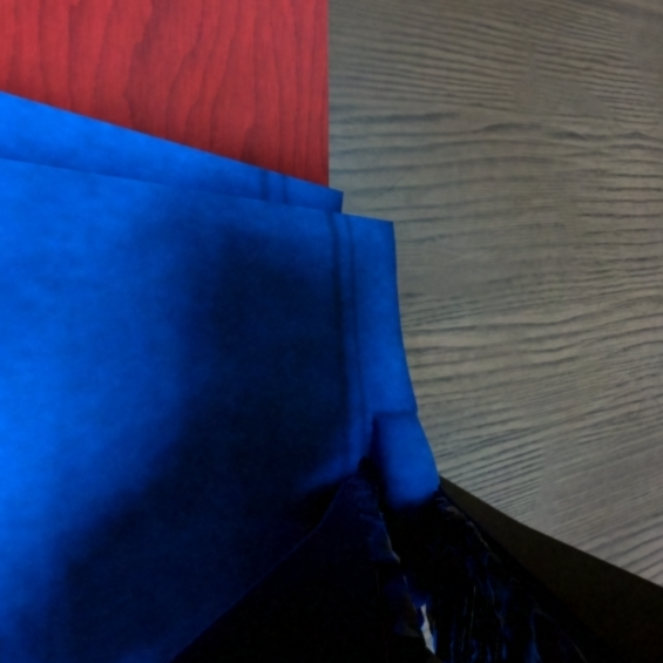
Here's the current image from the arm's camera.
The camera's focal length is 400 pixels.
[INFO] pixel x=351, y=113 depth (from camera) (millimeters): 209
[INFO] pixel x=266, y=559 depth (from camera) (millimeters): 79
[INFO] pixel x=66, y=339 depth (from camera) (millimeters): 58
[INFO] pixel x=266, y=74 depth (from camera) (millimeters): 90
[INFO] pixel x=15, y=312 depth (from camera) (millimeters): 54
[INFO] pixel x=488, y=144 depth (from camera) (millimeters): 237
